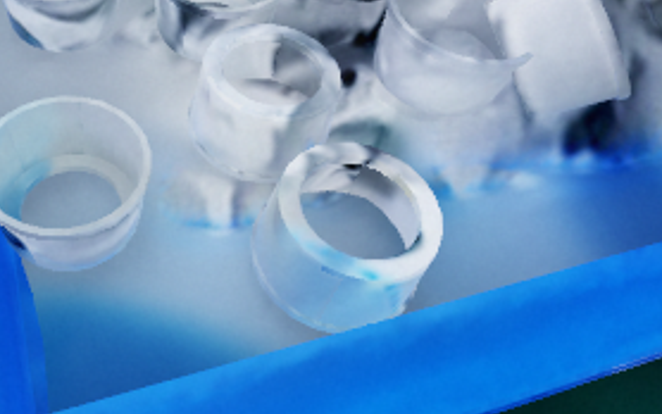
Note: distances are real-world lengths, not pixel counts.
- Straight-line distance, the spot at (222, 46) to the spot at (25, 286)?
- That's roughly 0.134 metres.
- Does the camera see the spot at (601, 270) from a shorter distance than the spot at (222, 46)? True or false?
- true
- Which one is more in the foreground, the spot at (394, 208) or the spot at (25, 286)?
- The spot at (394, 208), I think.
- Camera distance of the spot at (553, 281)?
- 0.154 metres or so.
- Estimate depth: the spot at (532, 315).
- It's about 0.147 metres away.
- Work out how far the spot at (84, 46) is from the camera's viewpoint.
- I'd estimate 0.220 metres.
